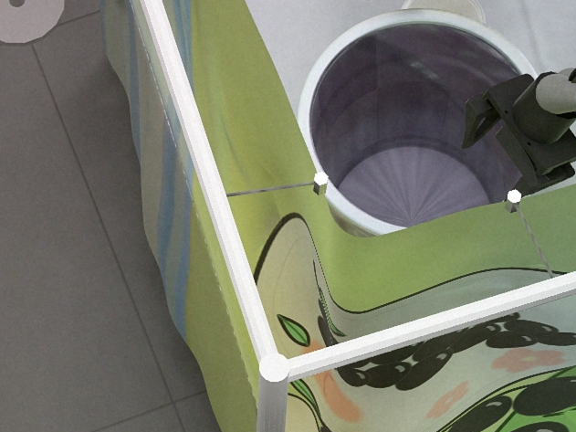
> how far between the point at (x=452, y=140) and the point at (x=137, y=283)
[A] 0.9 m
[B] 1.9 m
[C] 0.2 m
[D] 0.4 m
A
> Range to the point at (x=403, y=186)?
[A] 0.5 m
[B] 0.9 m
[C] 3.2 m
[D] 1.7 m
C
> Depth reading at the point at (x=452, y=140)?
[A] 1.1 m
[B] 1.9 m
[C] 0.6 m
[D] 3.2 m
D
